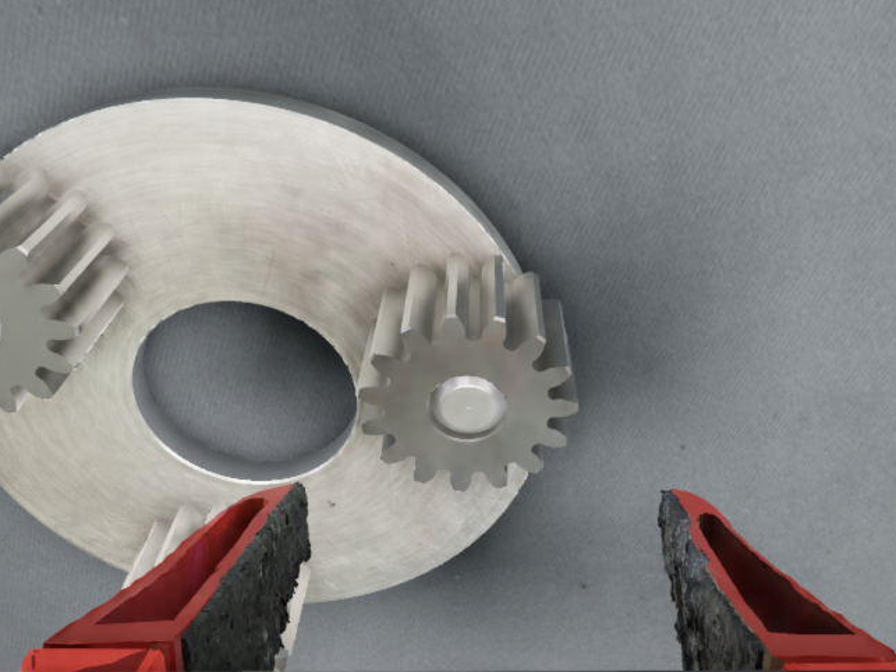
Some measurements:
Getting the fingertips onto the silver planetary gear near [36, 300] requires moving 3 in left, 1 in up and 0 in forward.
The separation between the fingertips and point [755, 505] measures 4 in.
